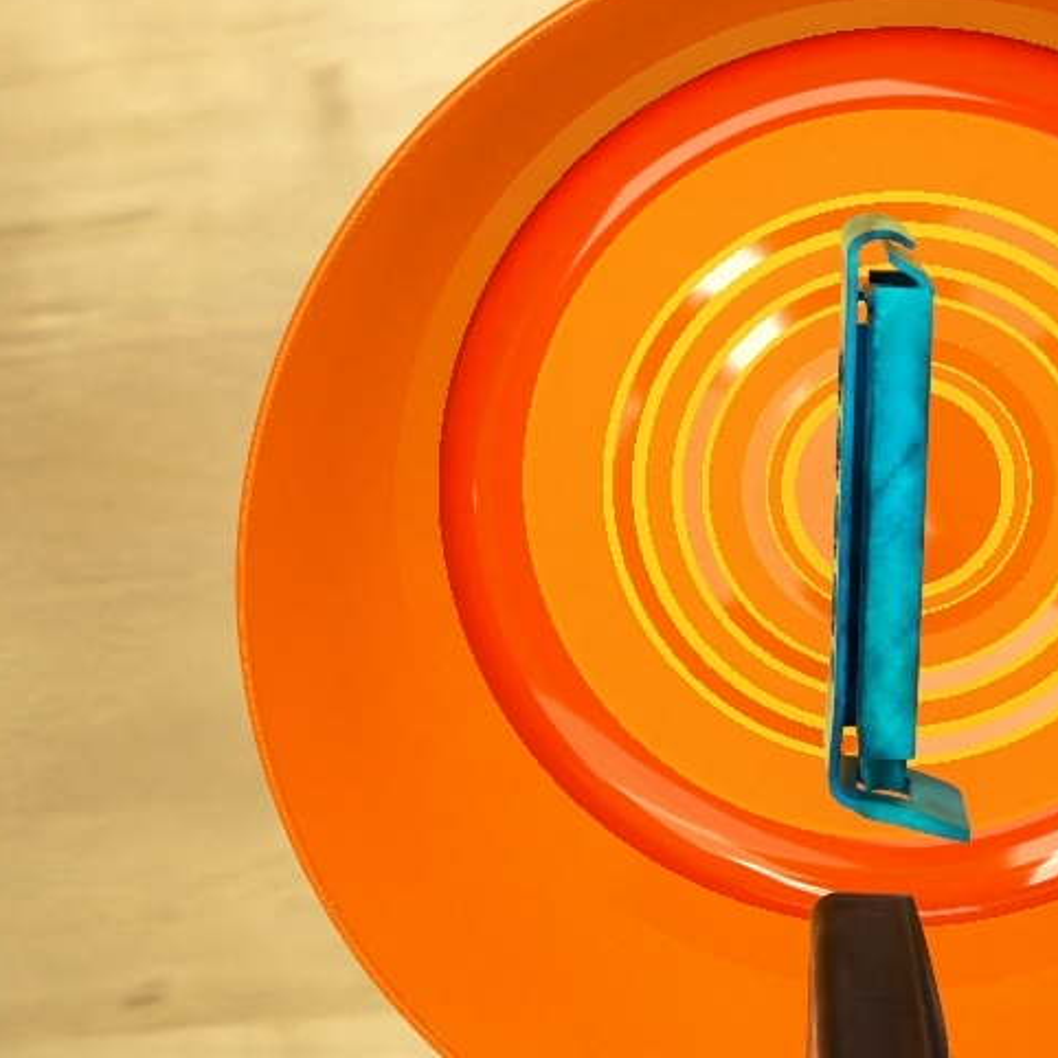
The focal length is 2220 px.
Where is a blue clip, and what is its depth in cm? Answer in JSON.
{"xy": [874, 376], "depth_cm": 21.7}
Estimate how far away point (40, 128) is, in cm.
23.0
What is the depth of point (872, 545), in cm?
22.0
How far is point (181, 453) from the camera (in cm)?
23.7
